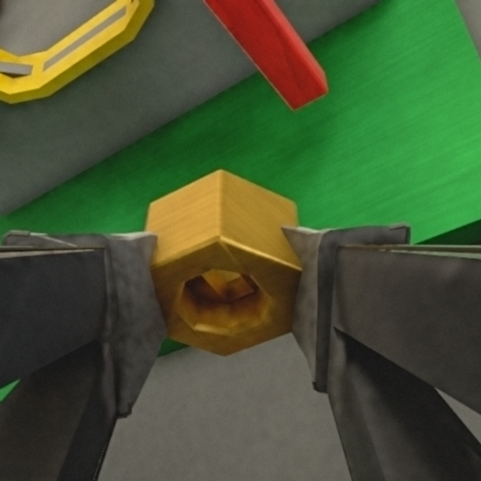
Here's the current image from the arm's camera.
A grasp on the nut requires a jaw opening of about 18 mm.
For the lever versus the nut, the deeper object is the lever.
